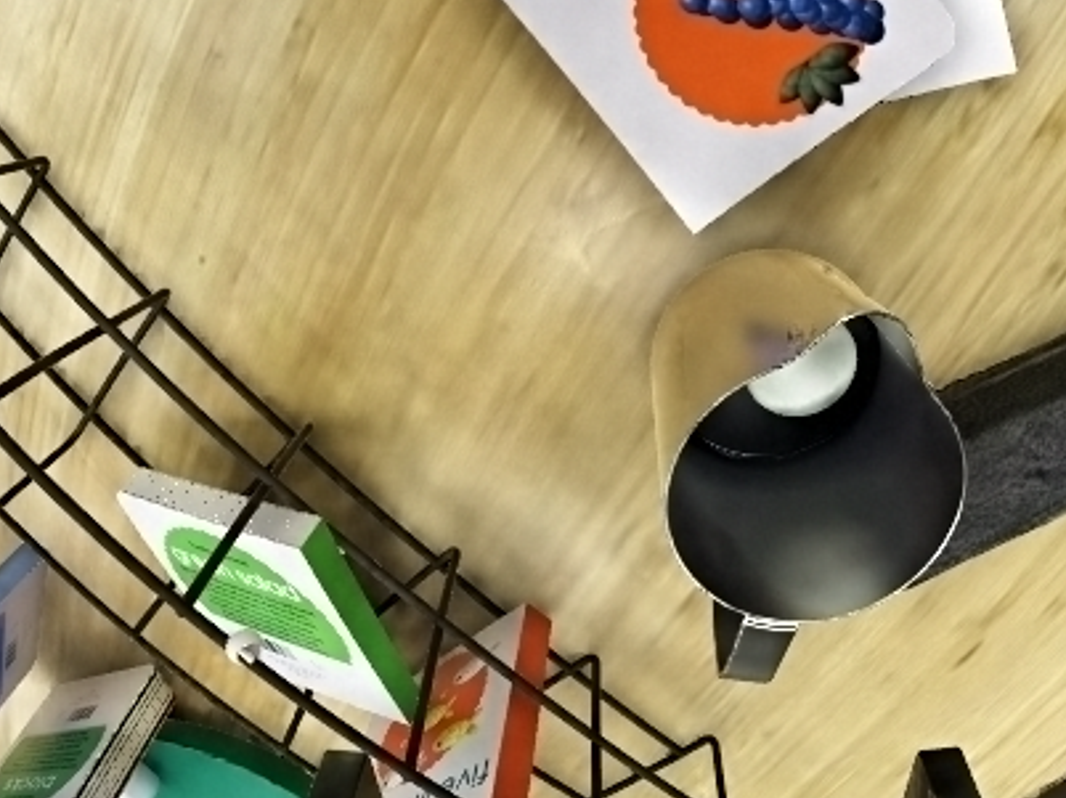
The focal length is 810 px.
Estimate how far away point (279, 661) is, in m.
0.271
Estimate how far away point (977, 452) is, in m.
0.228
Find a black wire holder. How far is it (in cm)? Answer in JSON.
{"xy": [247, 637], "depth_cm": 16.0}
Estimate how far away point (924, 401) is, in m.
0.197
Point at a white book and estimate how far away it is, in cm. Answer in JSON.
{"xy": [701, 46], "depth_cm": 18.6}
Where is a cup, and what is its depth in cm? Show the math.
Location: (757, 547)
Edge pixels: (729, 257), (860, 612)
Apparent size = √((860 - 729)² + (612 - 257)²) = 378 px
Physical size ≈ 10.1 cm
Distance from the camera = focal length · physical size / apparent size = 810 · 10.1 / 378 = 21.6 cm
